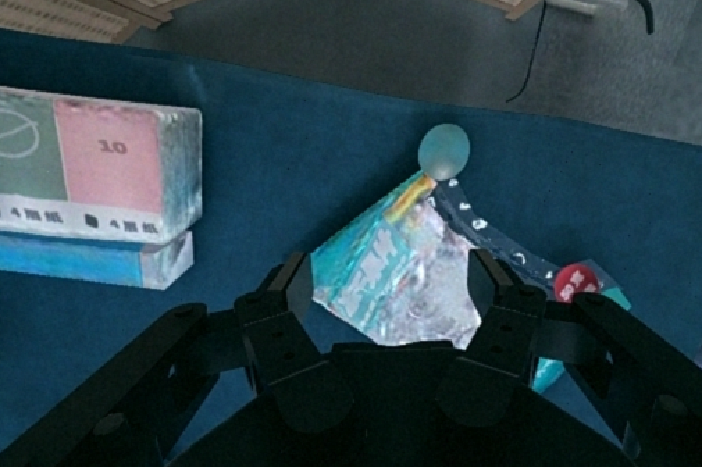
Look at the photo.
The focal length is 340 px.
Operator: In the image from the wrist camera, what shift lines the gripper up on pixel (688, 292)?
(A) right by 23.5 cm, then down by 6.7 cm
(B) left by 23.5 cm, then up by 6.7 cm
(C) left by 23.5 cm, then down by 6.7 cm
(D) right by 23.5 cm, then up by 6.7 cm
Robot: (A)
Operator: on the wrist cam picture how far up or down is pixel (25, 374) from where the fingers aim
(A) up by 13.5 cm
(B) down by 13.5 cm
Robot: (B)
Operator: Pixel (25, 374) is to the right of the end effector, true?
(A) No
(B) Yes
Robot: (A)
Operator: What's the distance from the claw tips to pixel (626, 227)?
(A) 19.9 cm
(B) 50.4 cm
(C) 31.7 cm
(D) 12.5 cm
Robot: (A)
Operator: How far is pixel (25, 374) from where the picture was taken?
(A) 16.4 cm
(B) 27.9 cm
Robot: (B)
